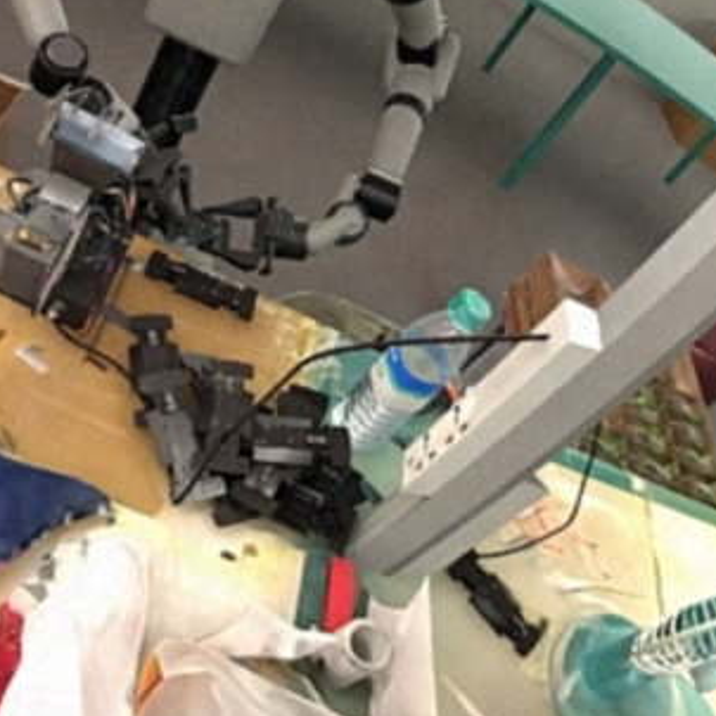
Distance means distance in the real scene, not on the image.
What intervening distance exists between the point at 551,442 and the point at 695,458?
3.515ft

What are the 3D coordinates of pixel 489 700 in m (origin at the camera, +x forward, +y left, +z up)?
(0.716, -0.128, -0.336)

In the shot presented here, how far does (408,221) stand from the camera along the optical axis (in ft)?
8.292

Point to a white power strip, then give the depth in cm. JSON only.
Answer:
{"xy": [449, 442], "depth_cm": 58.4}

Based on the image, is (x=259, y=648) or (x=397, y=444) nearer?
(x=259, y=648)

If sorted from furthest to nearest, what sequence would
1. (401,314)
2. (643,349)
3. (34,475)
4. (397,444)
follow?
(401,314) → (397,444) → (34,475) → (643,349)

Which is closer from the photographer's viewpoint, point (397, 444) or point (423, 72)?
point (397, 444)

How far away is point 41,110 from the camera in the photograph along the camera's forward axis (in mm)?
1946

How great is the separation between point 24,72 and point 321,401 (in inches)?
68.53

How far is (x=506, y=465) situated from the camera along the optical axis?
59.7 centimetres

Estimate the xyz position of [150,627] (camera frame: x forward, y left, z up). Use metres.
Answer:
(0.598, 0.164, -0.220)

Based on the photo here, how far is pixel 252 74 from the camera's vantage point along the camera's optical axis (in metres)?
2.590

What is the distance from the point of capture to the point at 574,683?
747mm

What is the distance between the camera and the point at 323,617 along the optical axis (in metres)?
0.685

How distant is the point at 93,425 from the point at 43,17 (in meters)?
0.501

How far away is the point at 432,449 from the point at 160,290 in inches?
14.41

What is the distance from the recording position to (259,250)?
101.9cm

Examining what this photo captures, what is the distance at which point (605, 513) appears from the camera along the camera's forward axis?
0.969 metres
